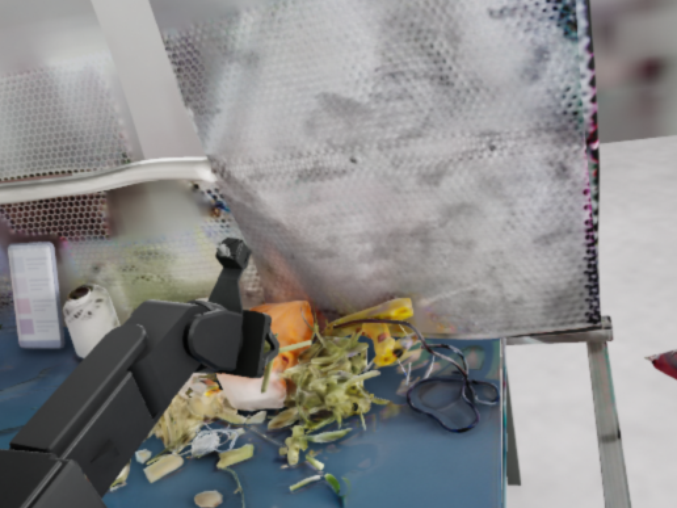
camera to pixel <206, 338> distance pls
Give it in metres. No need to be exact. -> 0.73
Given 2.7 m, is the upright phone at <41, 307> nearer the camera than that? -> yes
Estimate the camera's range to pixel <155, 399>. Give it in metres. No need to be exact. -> 0.69
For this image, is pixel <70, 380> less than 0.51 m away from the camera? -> no
